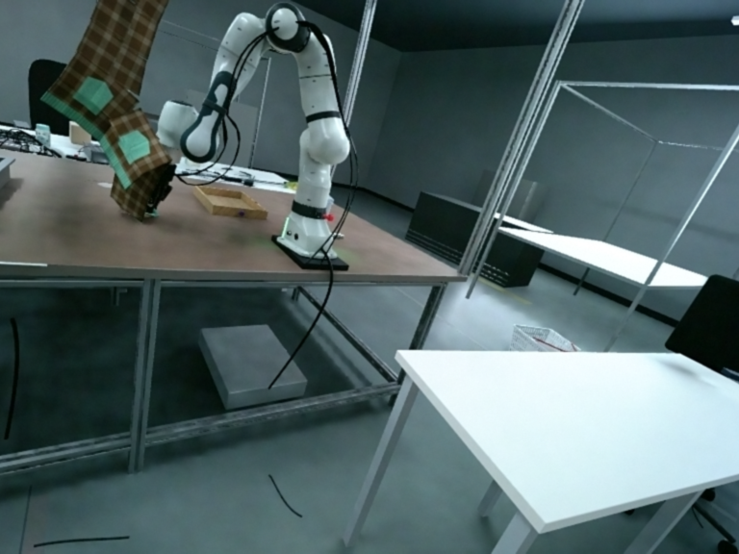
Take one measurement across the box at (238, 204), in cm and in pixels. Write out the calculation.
Actual size ≈ 28.8 cm
Endpoints: (198, 199), (265, 208)
Size in the image = sqrt((265 - 198)^2 + (208 - 199)^2) = 68 px
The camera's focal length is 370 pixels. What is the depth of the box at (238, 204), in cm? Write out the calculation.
Distance = focal length * actual size / size in the image = 370 * 28.8 / 68 = 156.7 cm
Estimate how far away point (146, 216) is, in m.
1.191
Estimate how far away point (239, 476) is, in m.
1.254
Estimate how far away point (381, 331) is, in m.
2.504
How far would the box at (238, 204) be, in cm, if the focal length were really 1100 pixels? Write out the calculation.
Distance = focal length * actual size / size in the image = 1100 * 28.8 / 68 = 465.9 cm
